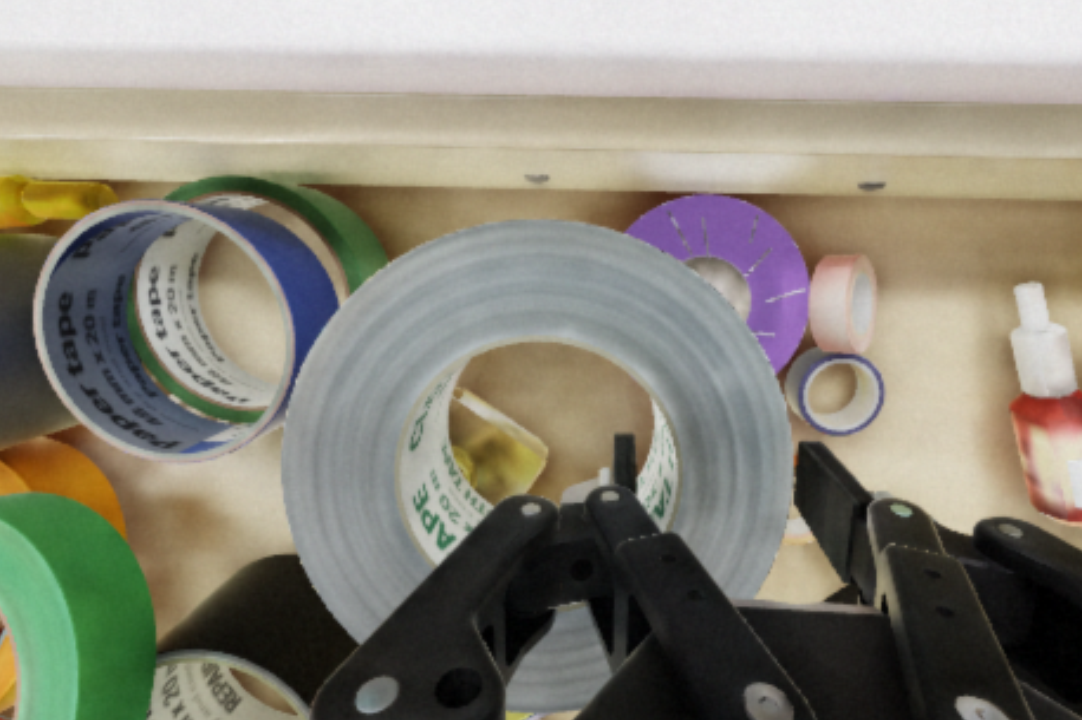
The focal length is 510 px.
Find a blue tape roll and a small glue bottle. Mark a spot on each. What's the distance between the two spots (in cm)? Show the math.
Blue tape roll: at (121, 414), depth ≈ 16.9 cm
Small glue bottle: at (1052, 468), depth ≈ 18.7 cm
Offset across the image ≈ 32.5 cm
Depth offset = 18.7 − 16.9 = 1.8 cm
Distance = √(offset across the image² + depth offset²) = √(32.5² + 1.8²) = 32.5 cm
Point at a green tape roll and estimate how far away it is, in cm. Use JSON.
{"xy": [76, 581], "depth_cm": 15.8}
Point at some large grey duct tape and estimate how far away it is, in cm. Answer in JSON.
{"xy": [400, 360], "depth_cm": 13.3}
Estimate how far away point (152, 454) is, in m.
0.16
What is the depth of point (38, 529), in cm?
16.3
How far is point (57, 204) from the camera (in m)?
0.19
